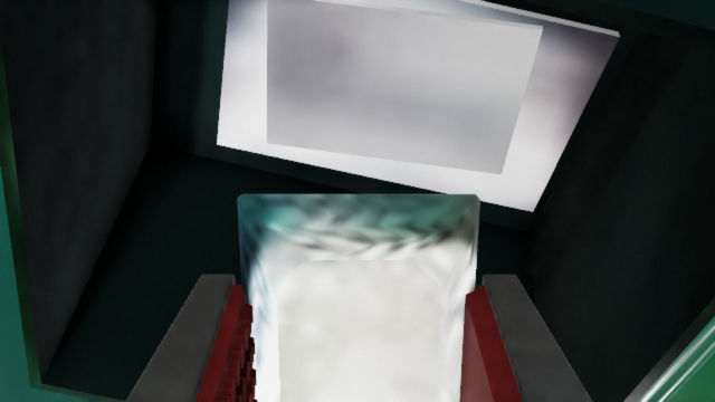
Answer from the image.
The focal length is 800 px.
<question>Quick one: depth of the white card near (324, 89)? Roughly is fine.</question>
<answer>roughly 18 centimetres</answer>
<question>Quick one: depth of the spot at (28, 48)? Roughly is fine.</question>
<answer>roughly 11 centimetres</answer>
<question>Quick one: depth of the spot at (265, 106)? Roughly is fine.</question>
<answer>roughly 19 centimetres</answer>
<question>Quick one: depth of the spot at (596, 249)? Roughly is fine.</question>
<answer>roughly 16 centimetres</answer>
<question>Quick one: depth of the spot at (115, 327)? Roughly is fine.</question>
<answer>roughly 16 centimetres</answer>
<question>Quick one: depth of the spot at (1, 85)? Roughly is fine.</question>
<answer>roughly 10 centimetres</answer>
